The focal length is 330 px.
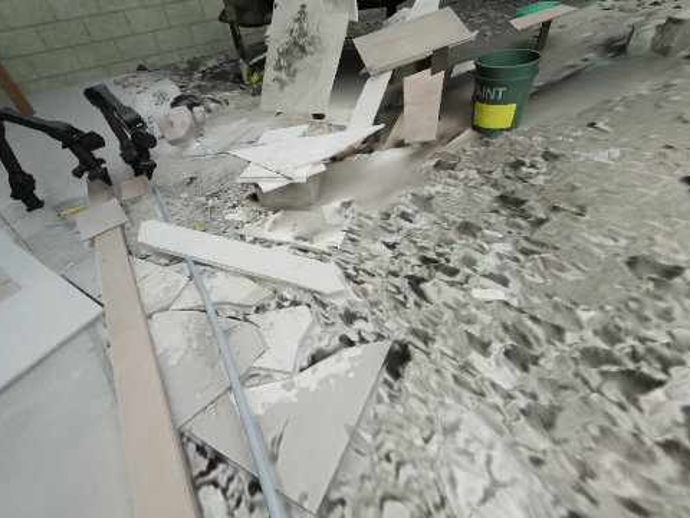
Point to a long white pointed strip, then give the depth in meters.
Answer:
[296,268], 0.954 meters

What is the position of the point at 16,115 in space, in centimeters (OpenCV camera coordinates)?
(-122.8, -53.5, 116.2)

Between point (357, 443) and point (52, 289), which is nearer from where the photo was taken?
point (357, 443)

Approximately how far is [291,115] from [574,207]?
1.627 meters

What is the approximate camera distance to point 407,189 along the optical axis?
124.0cm

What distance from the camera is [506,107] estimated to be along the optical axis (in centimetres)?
140.7

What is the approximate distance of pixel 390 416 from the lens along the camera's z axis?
65.7 centimetres

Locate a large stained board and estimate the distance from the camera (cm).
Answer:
[301,36], 164.5 cm

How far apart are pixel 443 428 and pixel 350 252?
0.565m

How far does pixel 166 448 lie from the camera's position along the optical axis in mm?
598

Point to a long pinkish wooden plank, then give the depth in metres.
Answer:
(150, 420), 0.638 metres

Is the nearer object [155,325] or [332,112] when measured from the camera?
[155,325]

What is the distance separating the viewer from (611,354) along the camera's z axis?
690mm

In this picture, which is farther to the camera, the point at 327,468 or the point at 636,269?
the point at 636,269

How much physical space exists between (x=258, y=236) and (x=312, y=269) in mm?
281

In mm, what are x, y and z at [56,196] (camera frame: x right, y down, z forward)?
(-1366, -297, 1480)

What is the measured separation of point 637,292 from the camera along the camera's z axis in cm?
78.4

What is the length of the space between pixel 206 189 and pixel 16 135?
194.0 centimetres

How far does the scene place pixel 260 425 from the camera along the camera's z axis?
648 millimetres

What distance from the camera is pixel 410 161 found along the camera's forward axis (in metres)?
1.395
